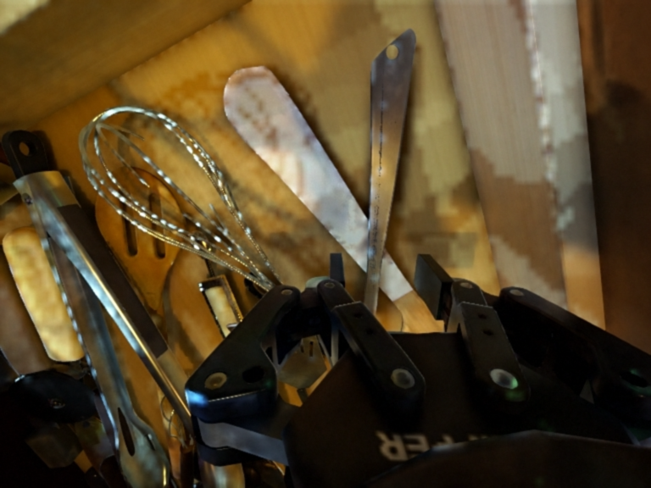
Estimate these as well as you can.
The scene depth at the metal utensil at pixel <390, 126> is 17 cm.
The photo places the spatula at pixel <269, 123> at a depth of 17 cm.
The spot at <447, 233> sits 20 cm from the camera.
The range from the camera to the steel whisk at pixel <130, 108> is 14 cm.
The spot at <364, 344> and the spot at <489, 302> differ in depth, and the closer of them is the spot at <364, 344>.
